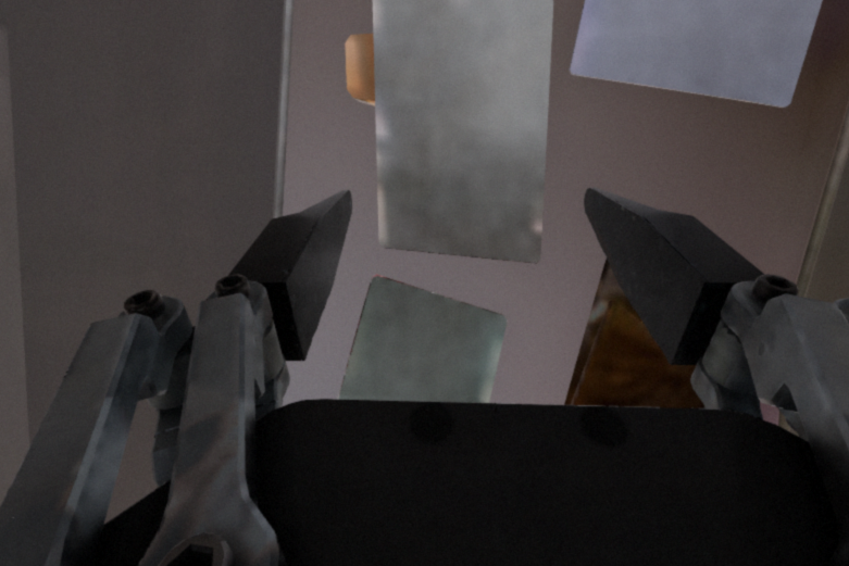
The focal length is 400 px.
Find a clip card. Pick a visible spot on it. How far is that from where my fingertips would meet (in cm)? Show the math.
Where the fingertips would meet: at (467, 190), depth ≈ 13.2 cm
Clip card: at (483, 181), depth ≈ 14.3 cm
Forward = object depth − fingertip depth = 14.3 − 13.2 = 1.1 cm
Right of the fingertips ≈ 0.7 cm
Down from the fingertips ≈ -0.5 cm
Distance = √(forward² + right² + down²) = √(1.1² + 0.7² + (-0.5)²) = 1.4 cm
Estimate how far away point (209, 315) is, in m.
0.053
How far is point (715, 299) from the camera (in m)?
0.072
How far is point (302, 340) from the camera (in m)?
0.083
